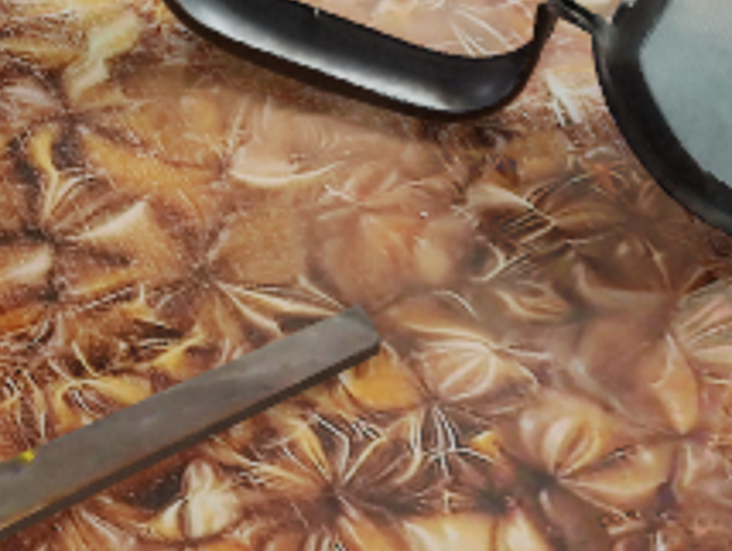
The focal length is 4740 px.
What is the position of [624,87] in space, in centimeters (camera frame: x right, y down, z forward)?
(8.5, -6.2, 157.1)

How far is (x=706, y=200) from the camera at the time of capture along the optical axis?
1.571 meters

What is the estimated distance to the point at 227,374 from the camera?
1.530m

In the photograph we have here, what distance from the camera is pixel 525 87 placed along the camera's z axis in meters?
1.612

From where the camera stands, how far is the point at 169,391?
59.89 inches

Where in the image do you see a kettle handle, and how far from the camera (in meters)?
(692, 121), 1.577 meters

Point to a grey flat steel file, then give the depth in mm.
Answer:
[206,412], 1516 mm

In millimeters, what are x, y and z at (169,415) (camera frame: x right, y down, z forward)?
(-63, 45, 1513)

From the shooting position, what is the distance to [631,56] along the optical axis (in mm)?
1575

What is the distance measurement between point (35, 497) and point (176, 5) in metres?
0.225

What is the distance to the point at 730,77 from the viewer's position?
160.2cm

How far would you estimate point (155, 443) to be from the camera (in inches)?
59.19

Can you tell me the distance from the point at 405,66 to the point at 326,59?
0.091ft

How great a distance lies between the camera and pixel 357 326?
61.11 inches
